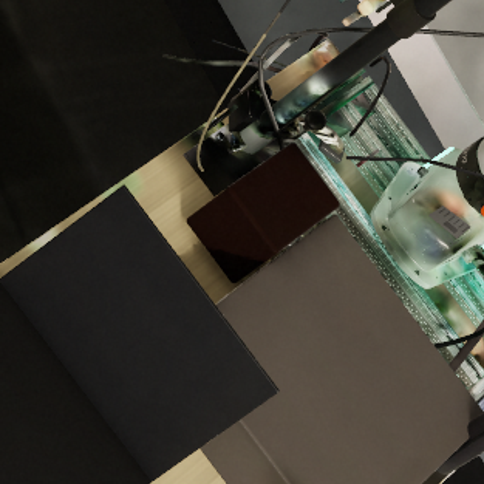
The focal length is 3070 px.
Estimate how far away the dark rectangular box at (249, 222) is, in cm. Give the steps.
Real size ≈ 19.6 cm
Edge pixels: (208, 253), (316, 172)
Apparent size = √((316 - 208)² + (253 - 172)²) = 135 px
Distance from the camera = focal length · real size / apparent size = 3070 · 19.6 / 135 = 445.7 cm
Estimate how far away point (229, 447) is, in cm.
397.0
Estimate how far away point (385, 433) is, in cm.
412.9
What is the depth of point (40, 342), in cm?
385.8
